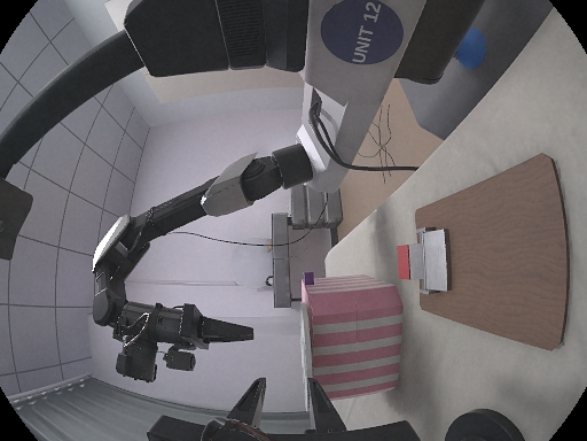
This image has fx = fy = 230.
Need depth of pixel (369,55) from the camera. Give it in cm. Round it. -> 17 cm
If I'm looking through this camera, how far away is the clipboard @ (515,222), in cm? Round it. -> 11 cm
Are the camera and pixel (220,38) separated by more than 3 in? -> Yes
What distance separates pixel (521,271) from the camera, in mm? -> 104 mm
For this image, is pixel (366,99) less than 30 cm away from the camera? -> Yes
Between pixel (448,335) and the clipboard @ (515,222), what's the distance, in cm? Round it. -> 15 cm
